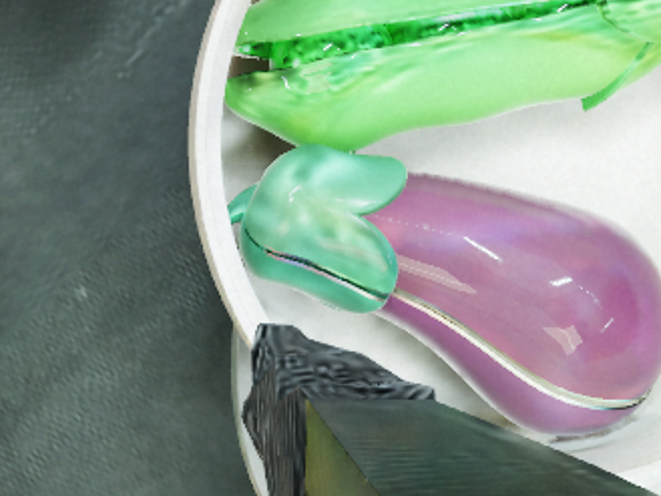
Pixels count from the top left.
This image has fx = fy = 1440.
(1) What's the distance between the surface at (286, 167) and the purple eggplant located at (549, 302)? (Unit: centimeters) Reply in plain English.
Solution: ~4.9 cm
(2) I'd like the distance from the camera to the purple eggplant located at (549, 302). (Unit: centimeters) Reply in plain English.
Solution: The purple eggplant located at (549, 302) sits about 24.4 cm away.
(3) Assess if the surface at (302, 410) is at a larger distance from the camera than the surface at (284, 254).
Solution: No
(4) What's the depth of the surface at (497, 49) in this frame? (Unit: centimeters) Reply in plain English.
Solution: Estimated at 25.2 cm.
